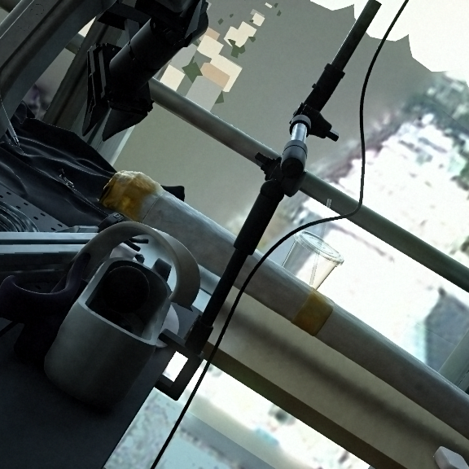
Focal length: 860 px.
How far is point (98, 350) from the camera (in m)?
0.726
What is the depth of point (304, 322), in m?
1.308
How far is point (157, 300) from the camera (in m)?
0.893
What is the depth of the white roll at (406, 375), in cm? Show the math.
Physical size: about 6.0 cm
Endpoints: (397, 390), (418, 359)
Size in the image = sqrt((418 - 397)^2 + (390 - 359)^2) = 37 px
Distance from the camera = focal length * physical size / size in the image = 860 * 6.0 / 37 = 139.5 cm
